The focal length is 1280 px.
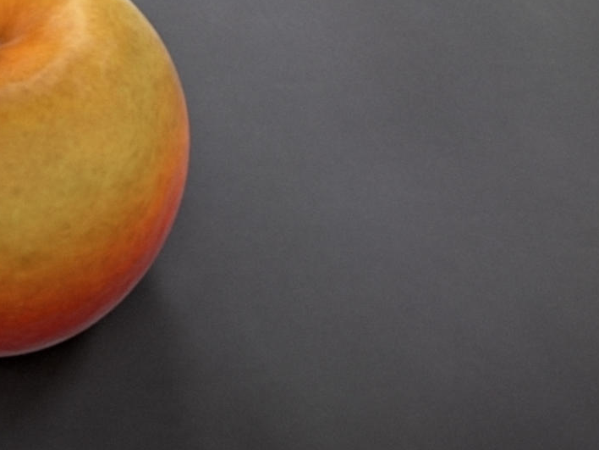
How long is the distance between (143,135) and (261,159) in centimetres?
7.7

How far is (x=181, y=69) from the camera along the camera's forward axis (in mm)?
290

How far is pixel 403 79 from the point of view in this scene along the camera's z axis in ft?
0.984

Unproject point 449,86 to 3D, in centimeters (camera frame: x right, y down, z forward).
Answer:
(3.5, -3.2, 30.1)

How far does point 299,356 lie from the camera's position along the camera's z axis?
0.247 m

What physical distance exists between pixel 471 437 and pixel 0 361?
88 millimetres

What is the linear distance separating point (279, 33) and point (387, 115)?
0.034 meters

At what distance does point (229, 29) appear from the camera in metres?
0.301

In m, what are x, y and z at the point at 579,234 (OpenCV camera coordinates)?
(0.059, 0.002, 0.278)

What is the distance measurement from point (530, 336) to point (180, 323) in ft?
0.229

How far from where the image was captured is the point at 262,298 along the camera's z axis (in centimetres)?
25.4

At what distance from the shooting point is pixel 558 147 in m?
0.294

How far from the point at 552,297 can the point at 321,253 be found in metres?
0.048

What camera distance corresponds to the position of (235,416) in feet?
0.774

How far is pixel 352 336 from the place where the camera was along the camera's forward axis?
0.826 ft

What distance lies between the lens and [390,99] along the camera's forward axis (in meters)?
0.295

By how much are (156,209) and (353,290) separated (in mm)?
62

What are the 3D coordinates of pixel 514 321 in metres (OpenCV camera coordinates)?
(0.043, 0.019, 0.260)
